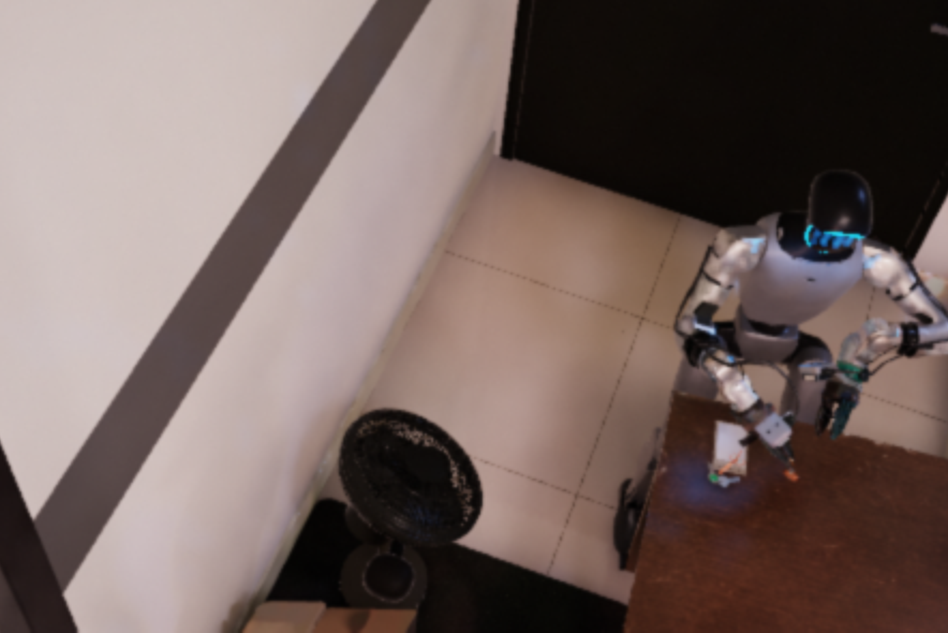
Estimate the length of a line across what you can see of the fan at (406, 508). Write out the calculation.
Actual span ~ 30.0 cm
Edges: (345, 508), (482, 508)
Span in the image = 482 - 345 = 137 px
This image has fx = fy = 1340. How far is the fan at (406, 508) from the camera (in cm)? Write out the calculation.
Distance = focal length * actual span / span in the image = 1340 * 30.0 / 137 = 293.4 cm
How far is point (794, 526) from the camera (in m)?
2.588
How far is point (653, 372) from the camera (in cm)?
367.5
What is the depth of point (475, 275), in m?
3.826
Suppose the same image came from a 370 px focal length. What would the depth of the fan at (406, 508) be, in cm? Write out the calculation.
Distance = focal length * actual span / span in the image = 370 * 30.0 / 137 = 81.0 cm
